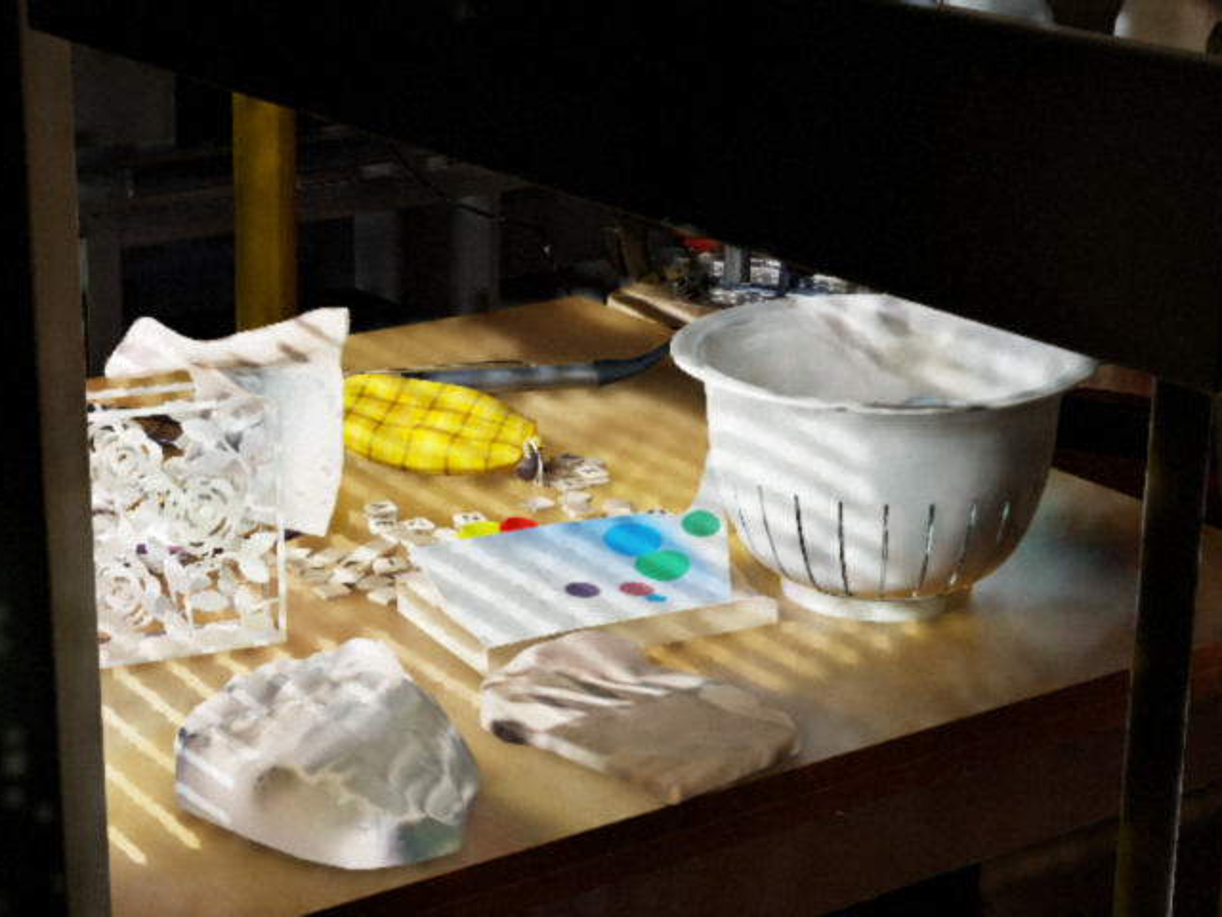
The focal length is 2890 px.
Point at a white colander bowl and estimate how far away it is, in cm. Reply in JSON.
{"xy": [827, 337], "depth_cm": 190.8}
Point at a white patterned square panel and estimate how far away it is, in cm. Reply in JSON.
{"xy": [117, 610], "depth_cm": 168.2}
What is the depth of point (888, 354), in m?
1.912
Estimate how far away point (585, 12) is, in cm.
82.9
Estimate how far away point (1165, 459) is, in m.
0.952
